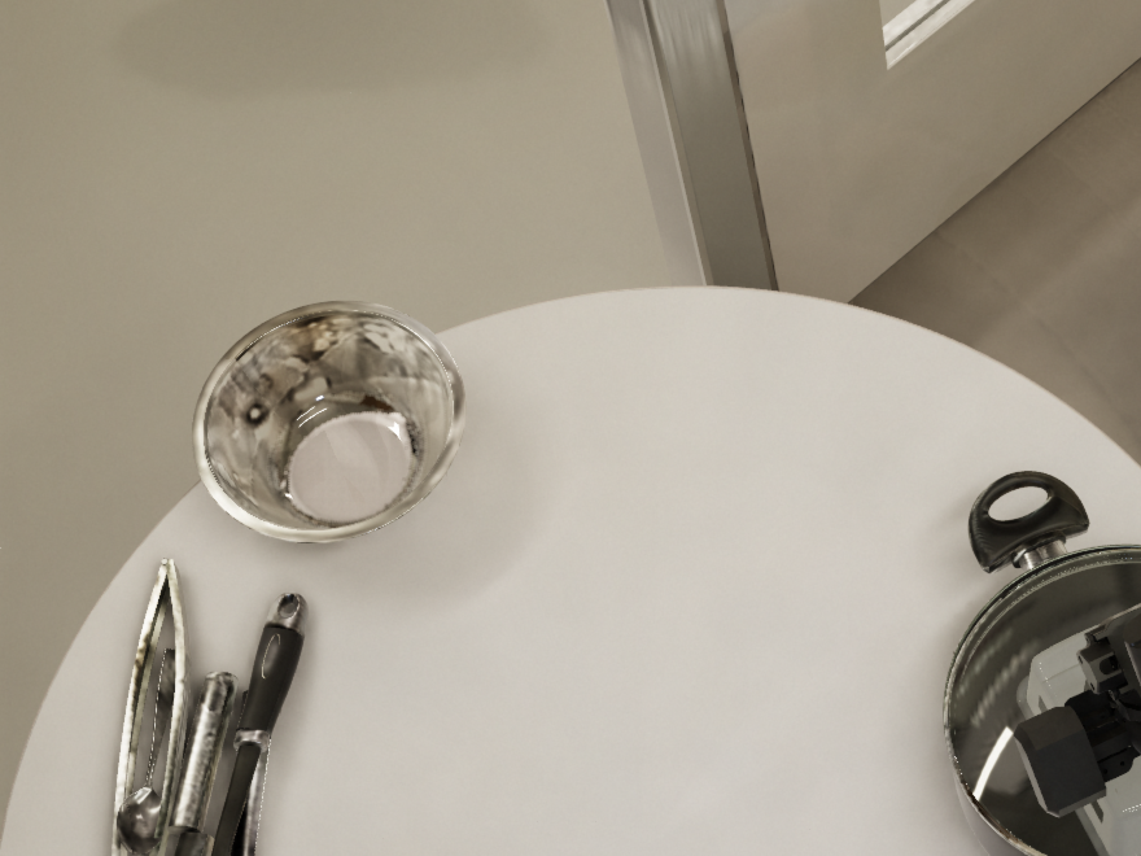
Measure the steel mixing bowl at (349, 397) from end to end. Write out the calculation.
Real span ≈ 20.1 cm
Endpoints: (191, 422), (465, 422)
Span in the image = 465 - 191 = 274 px
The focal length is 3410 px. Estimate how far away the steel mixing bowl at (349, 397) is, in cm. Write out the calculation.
Distance = focal length × real span / span in the image = 3410 × 20.1 / 274 = 250.1 cm
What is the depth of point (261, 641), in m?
2.434
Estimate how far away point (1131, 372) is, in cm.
333.9
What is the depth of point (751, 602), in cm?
244.2
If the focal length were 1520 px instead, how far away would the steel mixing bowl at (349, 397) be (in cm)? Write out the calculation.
Distance = focal length × real span / span in the image = 1520 × 20.1 / 274 = 111.5 cm
